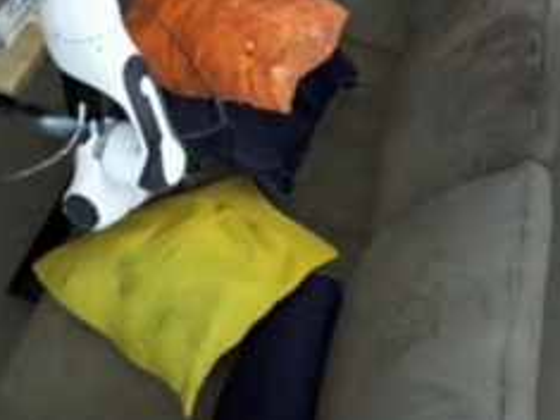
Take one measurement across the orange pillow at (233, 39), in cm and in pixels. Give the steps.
Real size ≈ 37.7 cm
Edge pixels: (131, 5), (315, 66)
Apparent size = √((315 - 131)² + (66 - 5)²) = 194 px
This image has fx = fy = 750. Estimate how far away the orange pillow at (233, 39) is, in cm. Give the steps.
Distance from the camera = focal length · real size / apparent size = 750 · 37.7 / 194 = 145.7 cm
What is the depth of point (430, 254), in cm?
114.4
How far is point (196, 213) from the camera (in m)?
1.379
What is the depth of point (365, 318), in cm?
119.1
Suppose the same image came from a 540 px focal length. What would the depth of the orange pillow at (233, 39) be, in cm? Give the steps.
Distance from the camera = focal length · real size / apparent size = 540 · 37.7 / 194 = 104.9 cm
